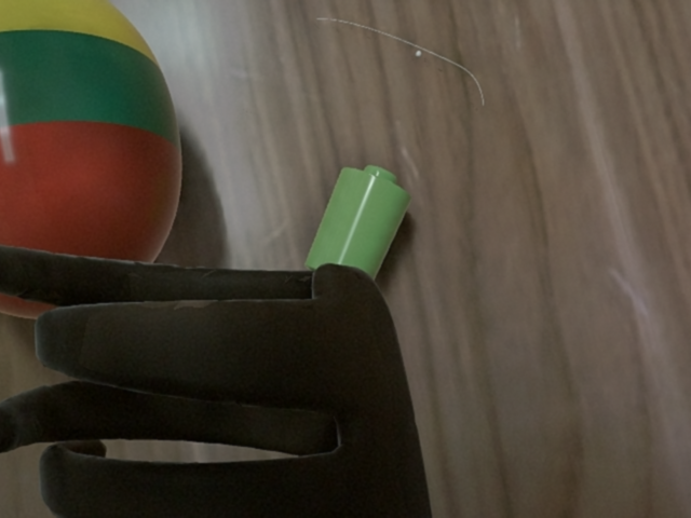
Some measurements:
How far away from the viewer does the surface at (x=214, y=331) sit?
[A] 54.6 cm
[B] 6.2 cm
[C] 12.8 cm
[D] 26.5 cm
B
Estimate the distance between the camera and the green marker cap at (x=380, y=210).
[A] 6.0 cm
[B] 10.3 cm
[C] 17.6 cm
C
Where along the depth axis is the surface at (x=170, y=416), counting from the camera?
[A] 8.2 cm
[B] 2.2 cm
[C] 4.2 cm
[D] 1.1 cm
A
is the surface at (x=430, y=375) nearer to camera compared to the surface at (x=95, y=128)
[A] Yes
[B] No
B
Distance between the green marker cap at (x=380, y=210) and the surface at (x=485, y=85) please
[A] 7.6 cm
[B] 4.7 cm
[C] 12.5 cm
B
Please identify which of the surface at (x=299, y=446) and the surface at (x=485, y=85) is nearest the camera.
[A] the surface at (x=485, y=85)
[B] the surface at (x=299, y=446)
B
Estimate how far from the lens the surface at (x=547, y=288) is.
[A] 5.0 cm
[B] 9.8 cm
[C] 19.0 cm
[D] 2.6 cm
C
